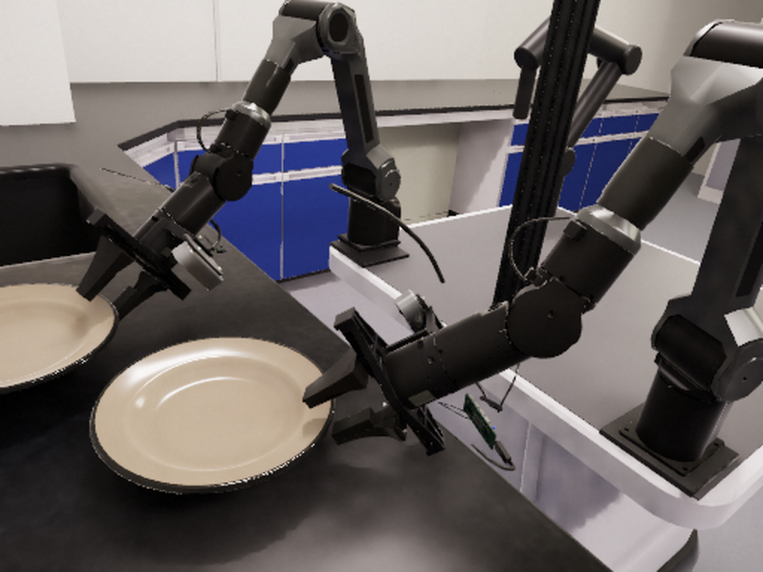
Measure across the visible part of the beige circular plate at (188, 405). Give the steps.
Real size ≈ 22.5 cm
Edge pixels: (91, 415), (333, 415)
Size in pixels = 333 - 91 = 242 px
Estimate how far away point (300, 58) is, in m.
0.761
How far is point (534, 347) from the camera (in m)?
0.457
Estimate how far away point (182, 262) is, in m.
0.667
